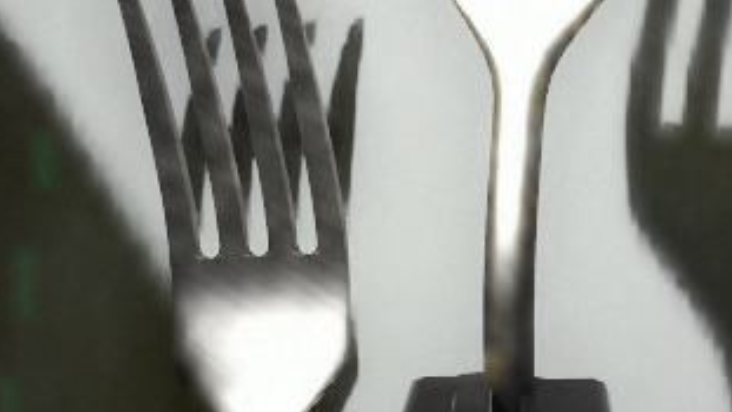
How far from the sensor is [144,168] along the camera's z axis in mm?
158

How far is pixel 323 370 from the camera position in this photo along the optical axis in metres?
0.150

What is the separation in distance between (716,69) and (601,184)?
20mm

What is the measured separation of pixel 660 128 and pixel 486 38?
50mm

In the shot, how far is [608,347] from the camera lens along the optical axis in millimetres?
144

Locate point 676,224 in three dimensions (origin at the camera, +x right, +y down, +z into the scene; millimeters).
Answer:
(39, 2, 141)

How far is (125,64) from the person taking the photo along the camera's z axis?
157 millimetres

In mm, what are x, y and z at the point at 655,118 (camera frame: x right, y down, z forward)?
(36, -11, 141)

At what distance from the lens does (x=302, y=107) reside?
14.5 cm

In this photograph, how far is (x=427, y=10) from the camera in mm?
147

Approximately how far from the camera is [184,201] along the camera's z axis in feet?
0.506

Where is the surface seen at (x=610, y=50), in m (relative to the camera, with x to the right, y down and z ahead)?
(0.031, -0.020, 0.141)

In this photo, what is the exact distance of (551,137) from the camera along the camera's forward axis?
0.144 meters

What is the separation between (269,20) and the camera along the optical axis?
0.499ft
